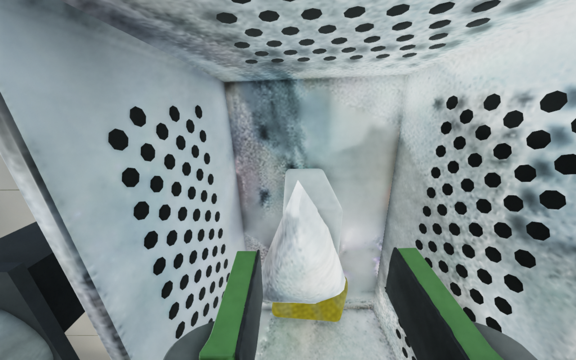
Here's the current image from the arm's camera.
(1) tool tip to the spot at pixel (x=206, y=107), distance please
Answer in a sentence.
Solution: The distance from the fingertips to the spot at pixel (x=206, y=107) is 10.7 centimeters.
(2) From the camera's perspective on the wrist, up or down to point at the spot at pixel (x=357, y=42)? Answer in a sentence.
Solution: From the wrist cam's viewpoint, getting the tool on the spot at pixel (x=357, y=42) means going up.
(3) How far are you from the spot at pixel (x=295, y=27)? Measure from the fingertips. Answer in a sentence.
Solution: The Euclidean distance from the gripper fingertips to the spot at pixel (x=295, y=27) is 9.4 centimeters.
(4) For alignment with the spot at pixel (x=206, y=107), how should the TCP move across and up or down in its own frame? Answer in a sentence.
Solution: In the end effector's frame, pointing the fingers straight at the spot at pixel (x=206, y=107) calls for a shift of 6.3 centimeters to the left and 6.8 centimeters up.
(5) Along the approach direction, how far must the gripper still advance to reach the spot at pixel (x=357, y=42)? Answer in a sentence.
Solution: Counting only the direction the gripper points, the spot at pixel (x=357, y=42) is ahead of the jaw tips by 2.4 centimeters.
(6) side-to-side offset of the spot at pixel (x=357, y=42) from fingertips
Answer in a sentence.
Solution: Relative to the jaws, the side-to-side position of the spot at pixel (x=357, y=42) is 1.4 centimeters to the right.
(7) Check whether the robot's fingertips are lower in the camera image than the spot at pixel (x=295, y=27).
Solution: Yes.
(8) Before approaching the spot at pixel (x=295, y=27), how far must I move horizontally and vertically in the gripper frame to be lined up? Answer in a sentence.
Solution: Aligning the claw with the spot at pixel (x=295, y=27) in the end effector's frame takes 1.3 centimeters to the left and 9.3 centimeters up.
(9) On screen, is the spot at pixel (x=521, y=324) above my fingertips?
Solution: No.
